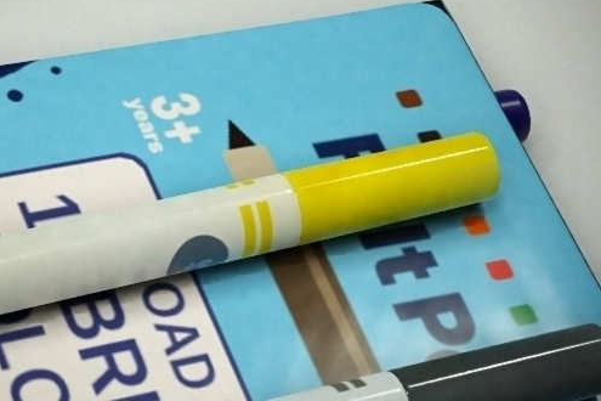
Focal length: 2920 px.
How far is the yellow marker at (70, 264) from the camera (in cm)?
56.9
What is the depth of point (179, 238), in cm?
56.9
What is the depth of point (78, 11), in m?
0.64
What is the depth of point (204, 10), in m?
0.65
